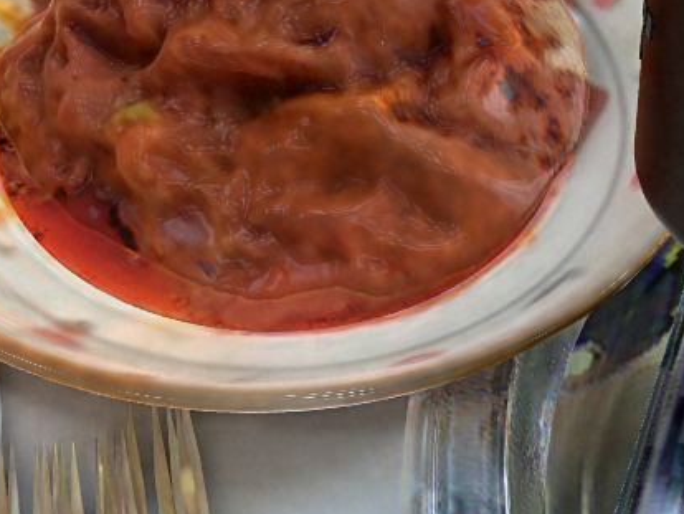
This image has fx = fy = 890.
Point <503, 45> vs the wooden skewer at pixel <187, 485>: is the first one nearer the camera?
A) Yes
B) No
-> B
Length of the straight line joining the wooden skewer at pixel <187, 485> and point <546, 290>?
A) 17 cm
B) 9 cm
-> B
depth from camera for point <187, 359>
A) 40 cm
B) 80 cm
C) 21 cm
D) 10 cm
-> C
